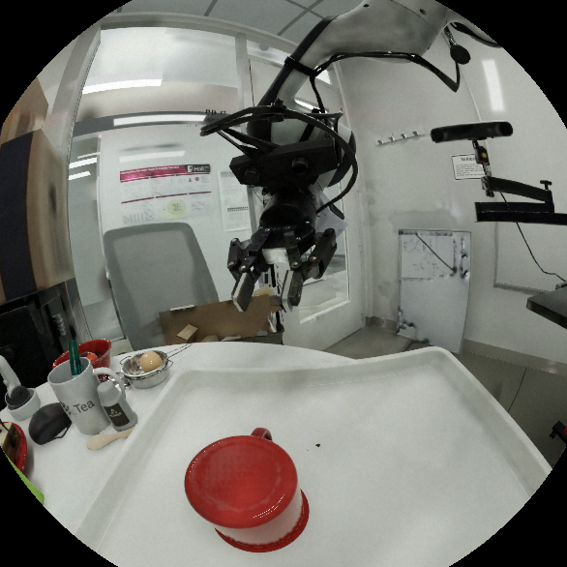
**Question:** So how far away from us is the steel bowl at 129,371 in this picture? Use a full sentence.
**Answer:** Along the camera's viewing axis, the steel bowl at 129,371 is 337 millimeters out.

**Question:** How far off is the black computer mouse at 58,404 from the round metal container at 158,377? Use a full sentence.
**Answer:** The black computer mouse at 58,404 lies at a distance from the round metal container at 158,377 of about 209 millimeters.

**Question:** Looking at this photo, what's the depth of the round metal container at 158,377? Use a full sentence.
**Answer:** The round metal container at 158,377 sits 328 millimeters from the camera.

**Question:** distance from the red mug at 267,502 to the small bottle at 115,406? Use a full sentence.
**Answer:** A straight line from the red mug at 267,502 to the small bottle at 115,406 would be 255 millimeters long.

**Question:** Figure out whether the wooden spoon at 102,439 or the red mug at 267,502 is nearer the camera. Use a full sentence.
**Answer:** Measured from the camera, the closer of the red mug at 267,502 and the wooden spoon at 102,439 is the red mug.

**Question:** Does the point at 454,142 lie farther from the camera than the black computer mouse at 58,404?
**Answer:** yes

